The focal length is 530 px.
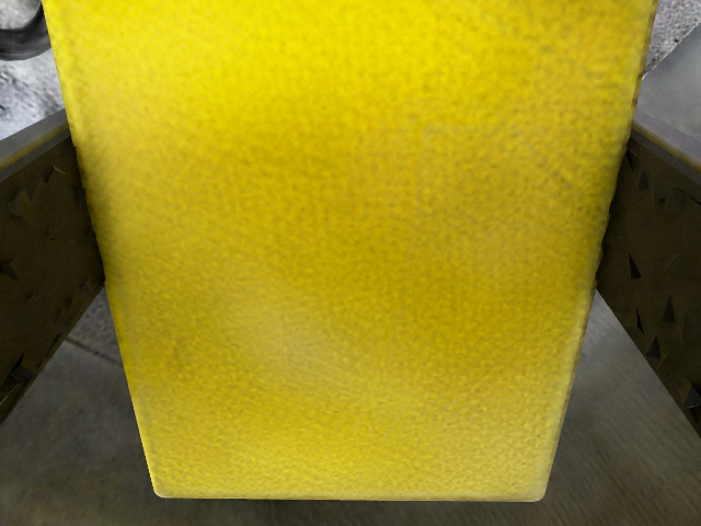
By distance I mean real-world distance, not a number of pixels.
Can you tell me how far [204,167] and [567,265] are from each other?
53 mm

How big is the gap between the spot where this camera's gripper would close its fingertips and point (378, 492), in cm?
5.9

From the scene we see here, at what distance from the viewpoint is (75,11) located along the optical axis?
0.207 feet

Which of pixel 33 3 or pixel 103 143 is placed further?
pixel 33 3

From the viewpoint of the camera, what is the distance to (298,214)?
74 millimetres

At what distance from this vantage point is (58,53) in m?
0.065

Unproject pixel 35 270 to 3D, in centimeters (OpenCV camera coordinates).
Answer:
(-3.7, 0.1, 6.2)

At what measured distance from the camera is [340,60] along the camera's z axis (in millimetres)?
65

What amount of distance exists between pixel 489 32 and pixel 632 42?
0.017 metres

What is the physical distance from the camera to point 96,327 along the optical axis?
0.547ft

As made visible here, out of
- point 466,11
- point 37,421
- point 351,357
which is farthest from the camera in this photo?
point 37,421

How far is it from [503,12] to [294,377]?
6.0cm

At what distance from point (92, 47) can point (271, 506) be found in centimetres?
13.6

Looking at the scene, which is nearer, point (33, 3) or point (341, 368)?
point (341, 368)

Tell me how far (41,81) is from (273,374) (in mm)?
133

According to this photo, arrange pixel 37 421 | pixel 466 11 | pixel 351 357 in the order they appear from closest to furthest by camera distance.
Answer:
pixel 466 11
pixel 351 357
pixel 37 421

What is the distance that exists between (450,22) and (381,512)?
0.148 metres

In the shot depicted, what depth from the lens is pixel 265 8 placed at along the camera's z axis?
6.3cm

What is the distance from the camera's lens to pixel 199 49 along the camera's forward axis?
0.065 metres

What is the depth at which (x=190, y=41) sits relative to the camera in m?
0.064

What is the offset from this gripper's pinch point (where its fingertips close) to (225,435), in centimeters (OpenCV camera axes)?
(-2.2, 4.6, 0.2)

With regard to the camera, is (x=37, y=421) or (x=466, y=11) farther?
(x=37, y=421)

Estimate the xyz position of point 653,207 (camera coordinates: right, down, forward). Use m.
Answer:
(0.036, -0.007, 0.063)

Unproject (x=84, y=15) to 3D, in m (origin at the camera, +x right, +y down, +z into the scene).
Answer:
(-0.032, -0.029, 0.063)

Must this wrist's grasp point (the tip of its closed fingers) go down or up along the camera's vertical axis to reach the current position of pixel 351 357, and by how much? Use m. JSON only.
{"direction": "down", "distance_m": 0.031}

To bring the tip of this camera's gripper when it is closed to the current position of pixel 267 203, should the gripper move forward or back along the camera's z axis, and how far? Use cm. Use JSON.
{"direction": "back", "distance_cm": 1.7}

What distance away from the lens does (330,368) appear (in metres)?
0.085
